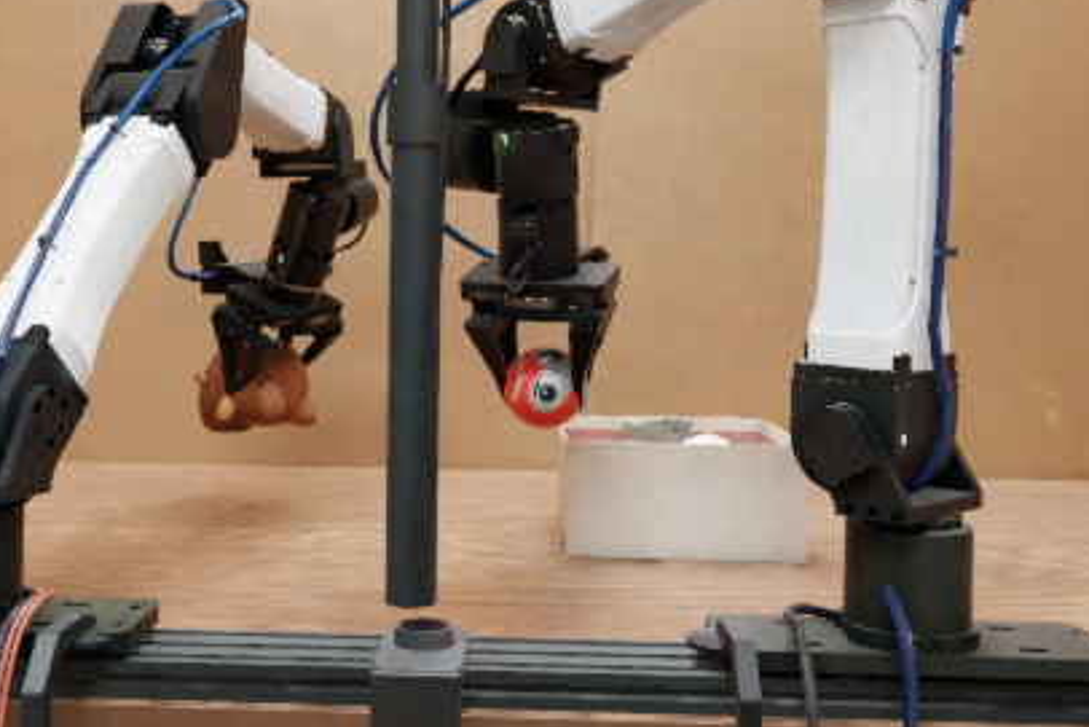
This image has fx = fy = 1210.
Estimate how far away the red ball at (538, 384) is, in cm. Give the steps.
Physical size ~ 5.7 cm
Opposite edges: (531, 349), (547, 428)
Apparent size = sqrt((547 - 531)**2 + (428 - 349)**2) = 81 px
Depth = focal length * physical size / apparent size = 1210 * 5.7 / 81 = 85.1 cm
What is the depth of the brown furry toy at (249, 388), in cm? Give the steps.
Physical size ~ 10.7 cm
Opposite edges: (198, 396), (308, 381)
Apparent size = sqrt((308 - 198)**2 + (396 - 381)**2) = 111 px
Depth = focal length * physical size / apparent size = 1210 * 10.7 / 111 = 116.6 cm
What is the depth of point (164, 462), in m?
1.418
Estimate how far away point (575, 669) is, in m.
0.610
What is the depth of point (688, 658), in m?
0.636
